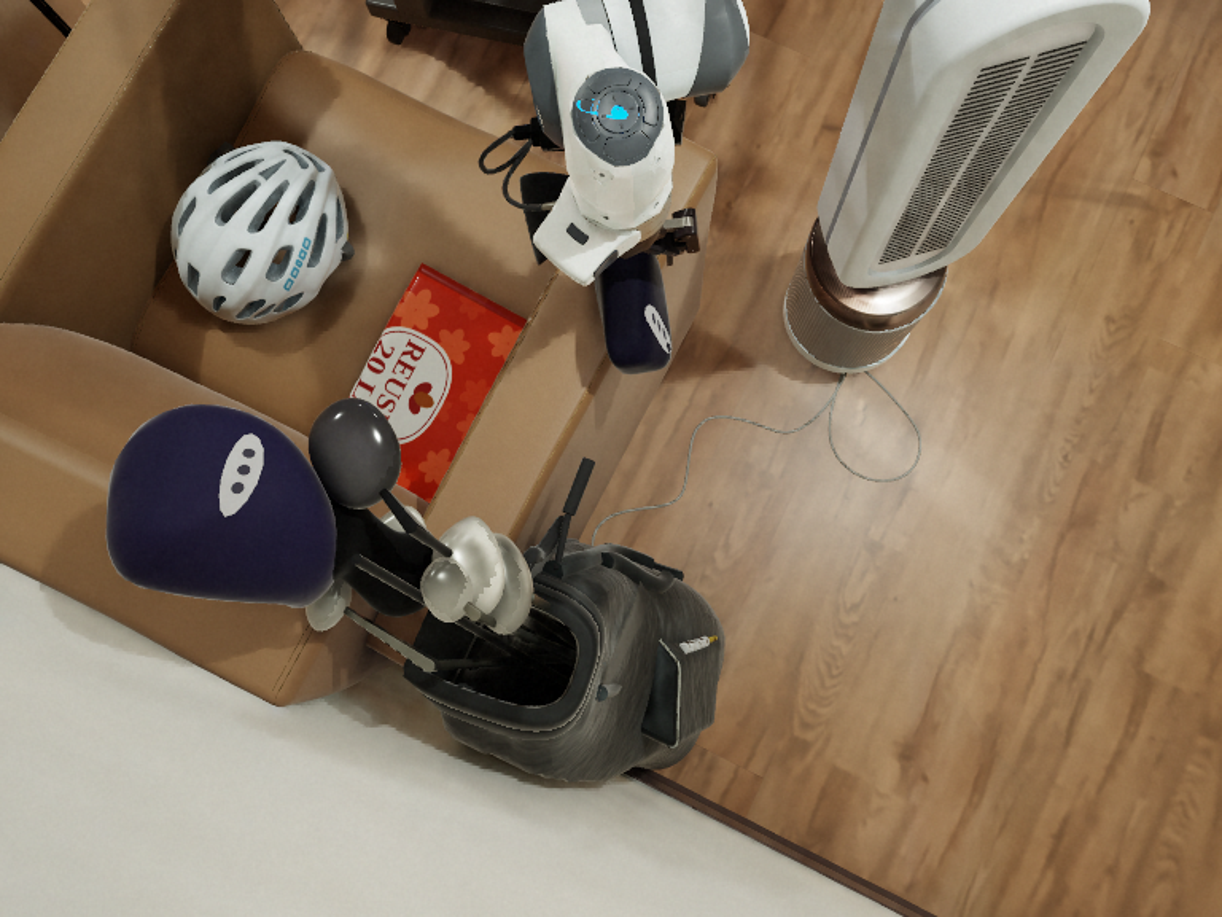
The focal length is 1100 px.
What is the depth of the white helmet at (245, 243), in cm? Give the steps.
Physical span ≈ 24.3 cm
Edges: (194, 297), (323, 162)
Span in the image = √((323 - 194)² + (297 - 162)²) = 187 px
Distance = focal length · physical span / span in the image = 1100 · 24.3 / 187 = 142.9 cm
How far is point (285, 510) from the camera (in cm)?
86.4
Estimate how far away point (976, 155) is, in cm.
120.7
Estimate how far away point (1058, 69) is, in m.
1.04
